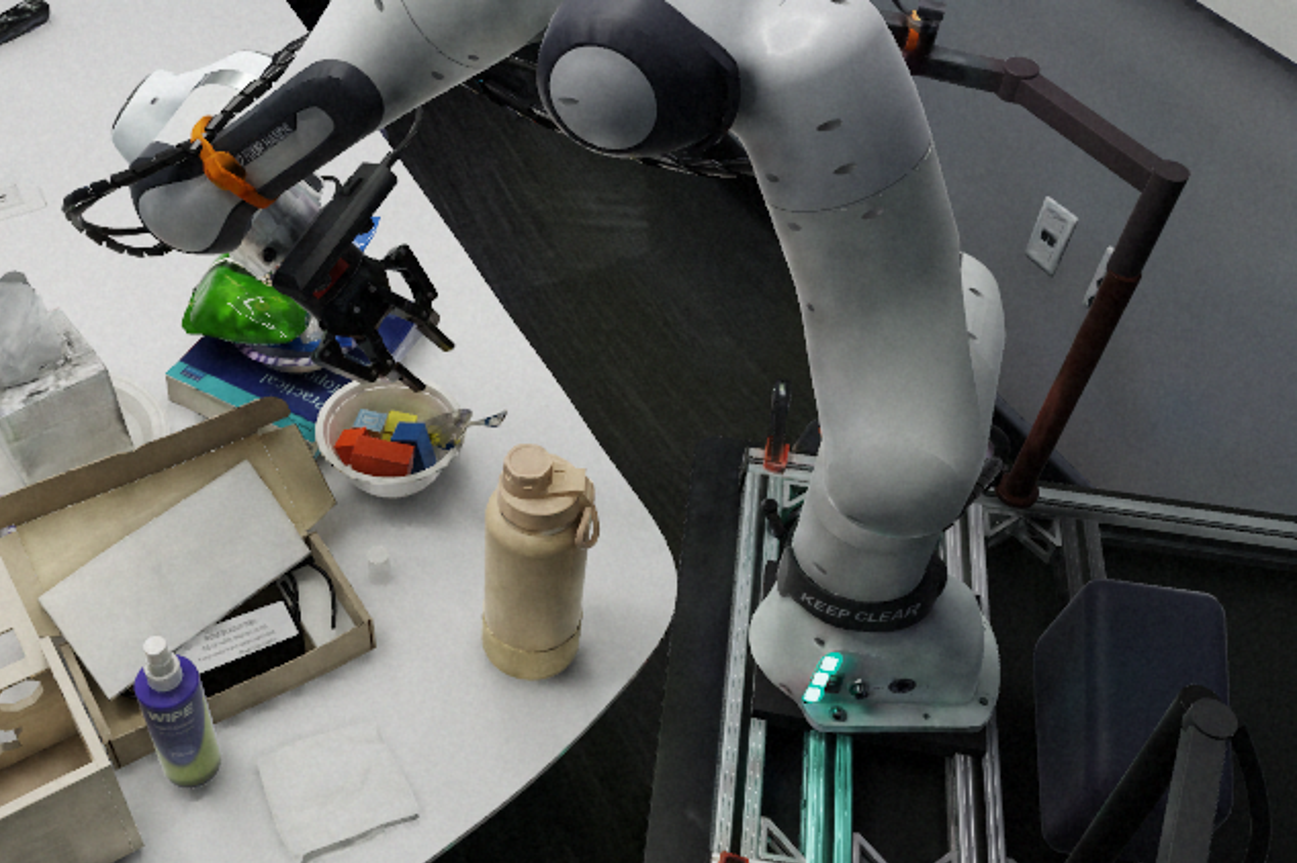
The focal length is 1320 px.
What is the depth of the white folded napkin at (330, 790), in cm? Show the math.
True span ~ 11.5 cm
Edge pixels: (274, 817), (394, 761)
Apparent span = sqrt((394 - 274)**2 + (817 - 761)**2) = 132 px
Depth = focal length * true span / apparent span = 1320 * 11.5 / 132 = 115.0 cm
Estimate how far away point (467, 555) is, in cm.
133.8
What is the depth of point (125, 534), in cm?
125.4
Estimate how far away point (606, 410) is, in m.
2.549
